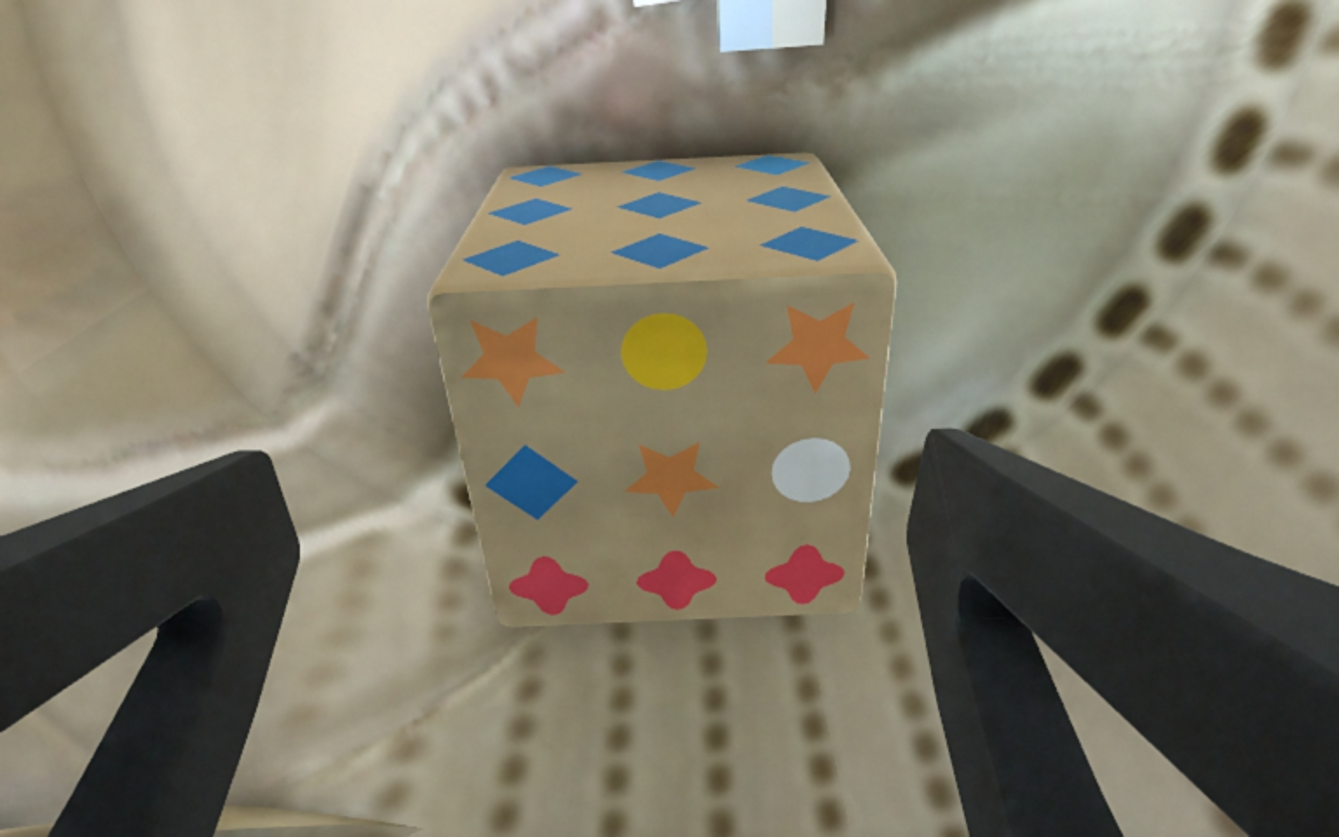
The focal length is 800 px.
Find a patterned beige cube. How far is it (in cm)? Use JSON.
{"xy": [630, 403], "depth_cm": 10.1}
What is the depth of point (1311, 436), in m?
0.12
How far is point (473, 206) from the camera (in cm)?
14.4
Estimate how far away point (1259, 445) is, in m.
0.13
